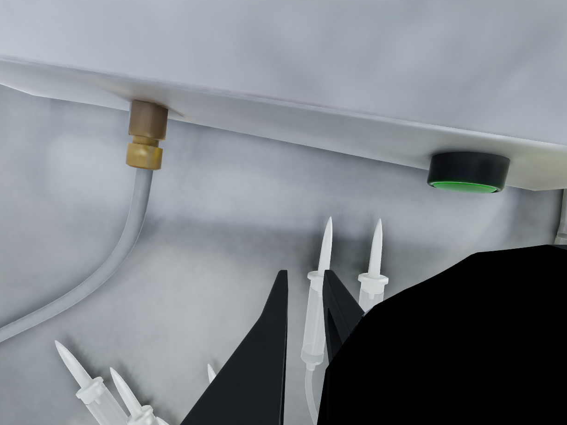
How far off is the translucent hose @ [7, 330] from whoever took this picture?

about 15.9 centimetres

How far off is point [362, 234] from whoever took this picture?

about 17.0 centimetres

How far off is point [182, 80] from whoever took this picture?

about 8.9 centimetres

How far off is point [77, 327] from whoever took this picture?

about 17.7 centimetres

